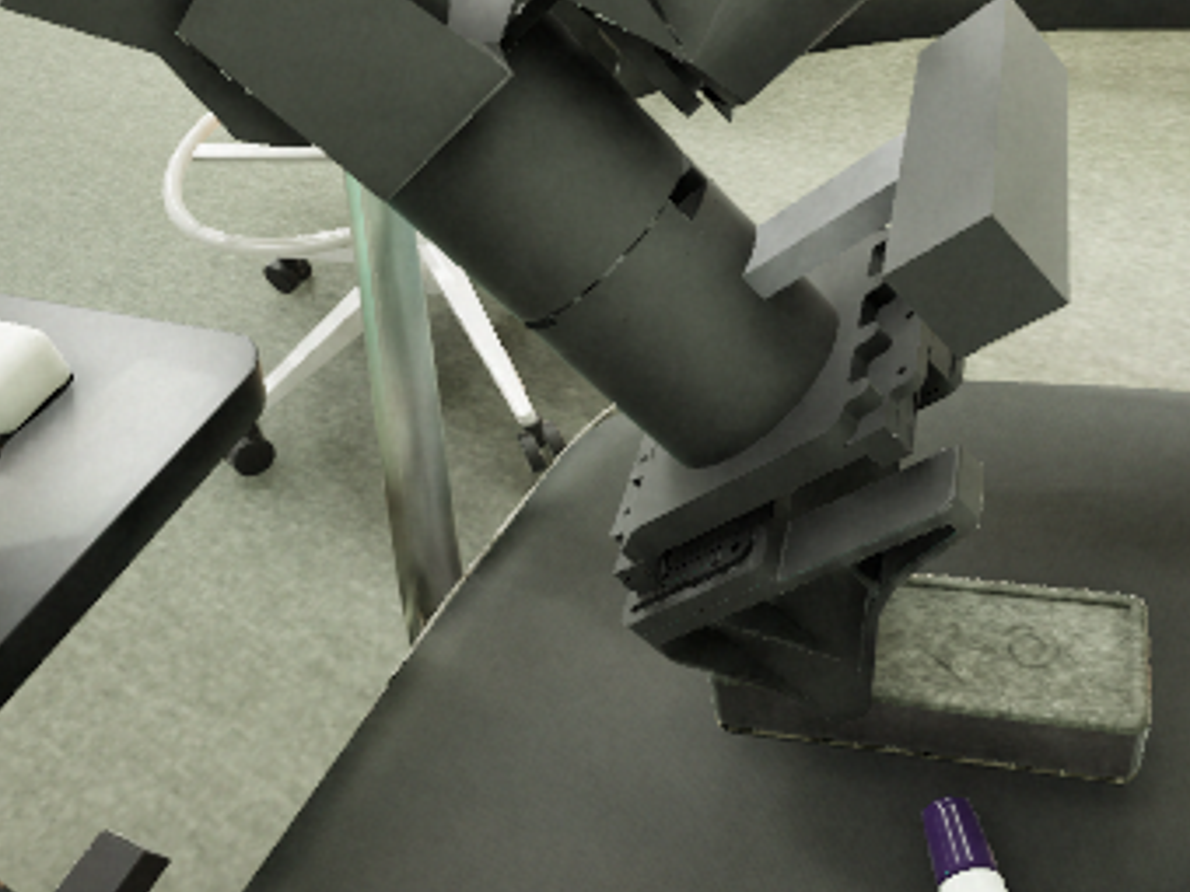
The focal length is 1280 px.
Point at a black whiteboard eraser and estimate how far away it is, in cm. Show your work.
Location: (1009, 645)
Edge pixels: (921, 758), (944, 577)
Span in the image = sqrt((944 - 921)**2 + (758 - 577)**2) = 182 px
Physical span ~ 5.5 cm
Distance from the camera = focal length * physical span / span in the image = 1280 * 5.5 / 182 = 38.7 cm
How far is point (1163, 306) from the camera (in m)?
1.635
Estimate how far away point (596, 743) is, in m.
0.428
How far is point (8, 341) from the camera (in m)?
0.434
